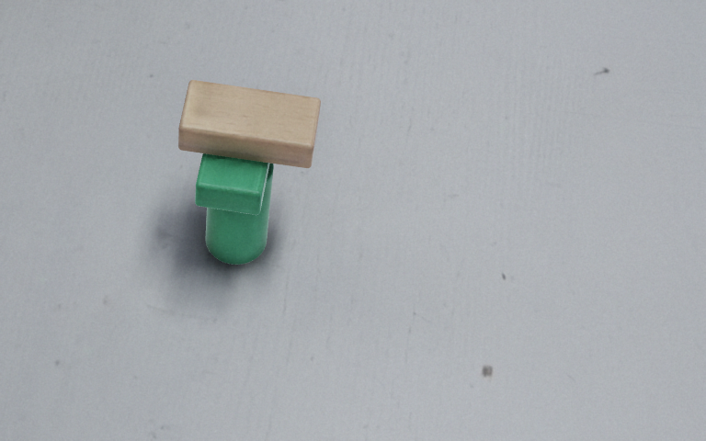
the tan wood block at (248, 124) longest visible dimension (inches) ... 2.4
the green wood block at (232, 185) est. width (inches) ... 1.2
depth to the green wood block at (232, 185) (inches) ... 29.5
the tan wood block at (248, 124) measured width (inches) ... 1.3
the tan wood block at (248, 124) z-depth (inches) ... 29.6
